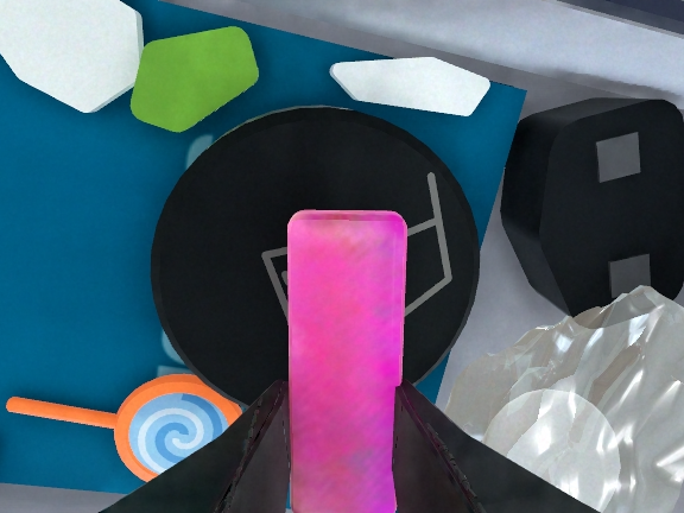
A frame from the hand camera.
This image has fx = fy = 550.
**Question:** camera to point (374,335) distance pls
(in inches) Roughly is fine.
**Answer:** 4 inches

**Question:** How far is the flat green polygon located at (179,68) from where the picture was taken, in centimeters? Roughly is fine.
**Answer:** 14 centimeters

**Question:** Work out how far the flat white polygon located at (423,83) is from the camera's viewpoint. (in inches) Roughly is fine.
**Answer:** 6 inches

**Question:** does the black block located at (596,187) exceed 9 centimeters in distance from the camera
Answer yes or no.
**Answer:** yes

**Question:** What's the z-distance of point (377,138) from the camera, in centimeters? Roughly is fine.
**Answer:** 15 centimeters

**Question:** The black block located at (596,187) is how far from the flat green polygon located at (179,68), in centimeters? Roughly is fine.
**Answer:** 12 centimeters

